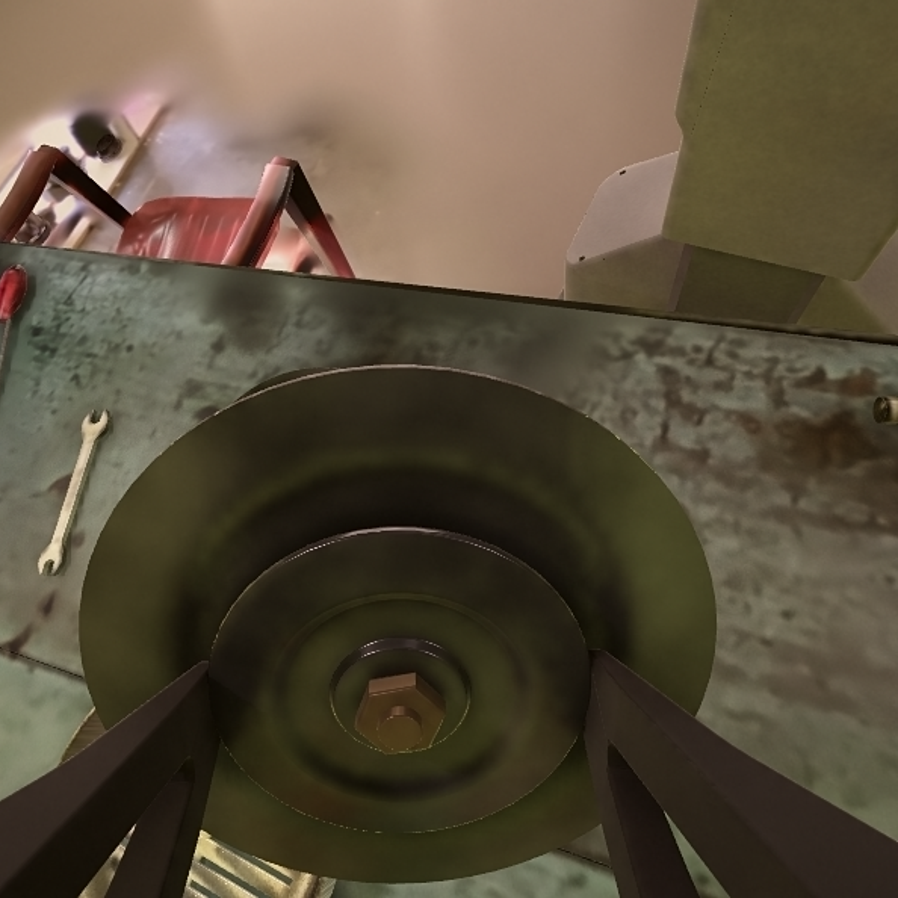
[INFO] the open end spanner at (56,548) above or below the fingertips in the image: Above.
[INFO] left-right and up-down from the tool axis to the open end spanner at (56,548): Left: 17.7 cm / down: 8.7 cm.
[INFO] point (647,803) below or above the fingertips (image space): Below.
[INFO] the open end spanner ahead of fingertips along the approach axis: 18.3 cm.
